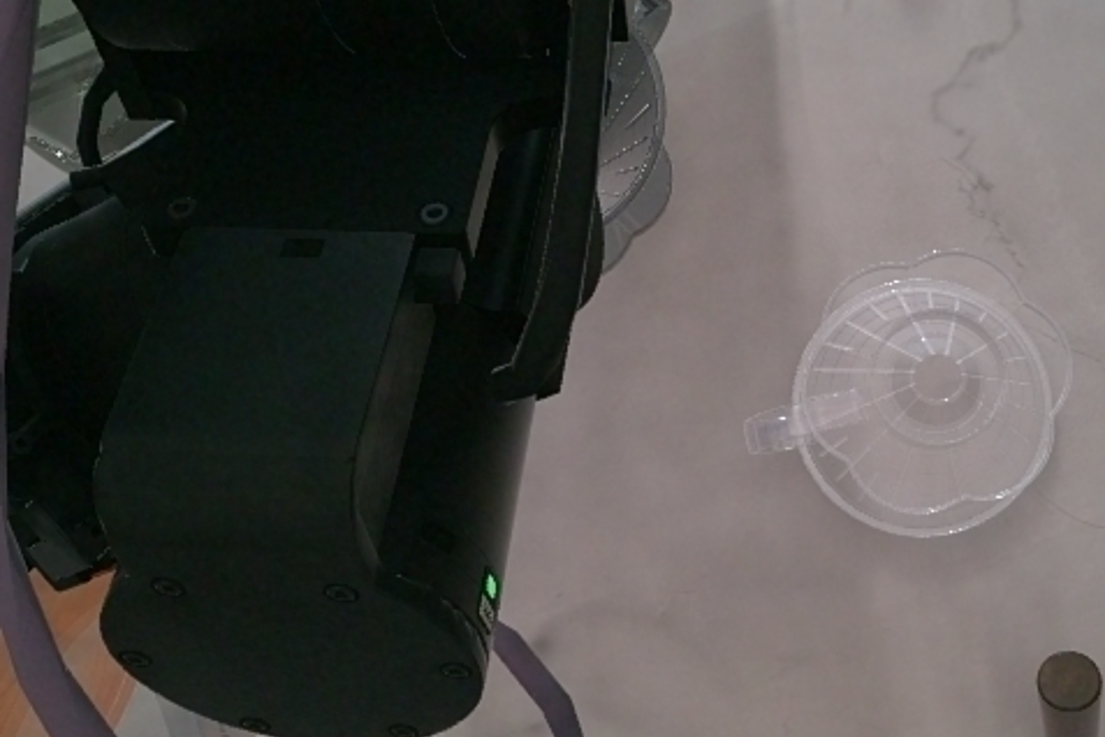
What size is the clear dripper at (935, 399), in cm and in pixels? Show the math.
True span ≈ 9.5 cm
Opposite edges: (822, 322), (1039, 470)
Apparent span = √((1039 − 822)² + (470 − 322)²) = 263 px
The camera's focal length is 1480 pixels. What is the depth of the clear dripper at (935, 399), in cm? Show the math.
Depth = focal length × true span / apparent span = 1480 × 9.5 / 263 = 53.5 cm
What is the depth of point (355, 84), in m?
0.242
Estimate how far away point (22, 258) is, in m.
0.304
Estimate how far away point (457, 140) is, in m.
0.233
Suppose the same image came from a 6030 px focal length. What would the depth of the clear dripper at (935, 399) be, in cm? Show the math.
Depth = focal length × true span / apparent span = 6030 × 9.5 / 263 = 217.8 cm
